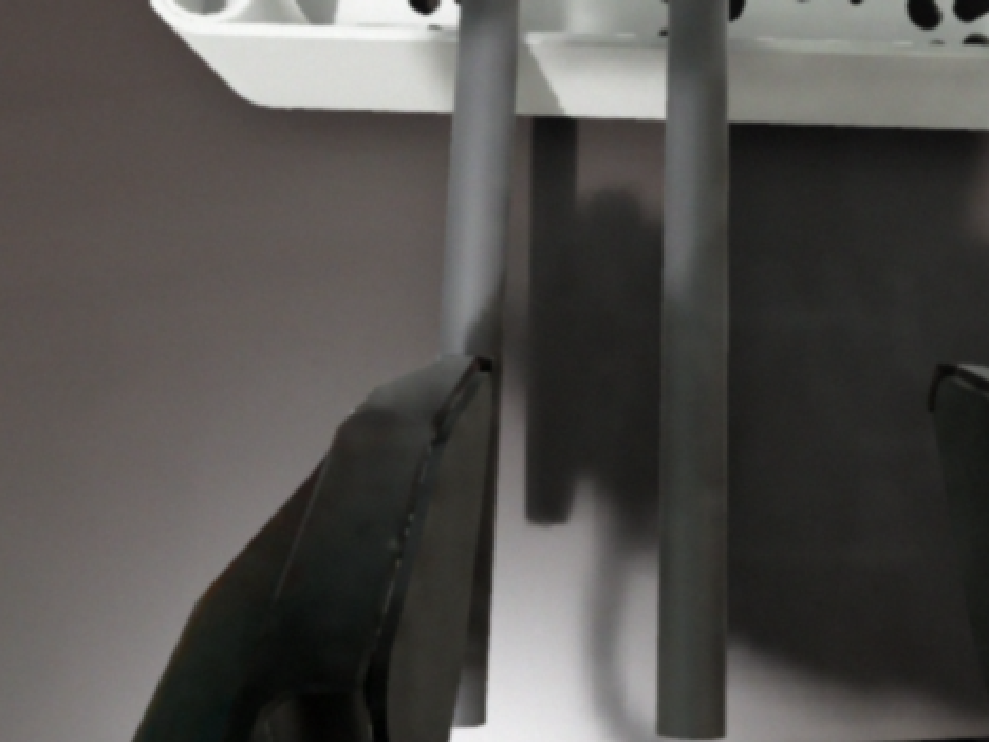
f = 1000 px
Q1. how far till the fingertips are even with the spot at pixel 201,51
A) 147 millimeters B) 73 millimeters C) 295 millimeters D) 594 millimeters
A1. B

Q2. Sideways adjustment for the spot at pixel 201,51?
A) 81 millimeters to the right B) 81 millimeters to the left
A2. B

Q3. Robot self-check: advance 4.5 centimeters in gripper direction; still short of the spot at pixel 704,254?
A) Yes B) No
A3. B

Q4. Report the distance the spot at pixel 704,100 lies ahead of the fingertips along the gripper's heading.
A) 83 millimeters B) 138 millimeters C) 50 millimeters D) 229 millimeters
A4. C

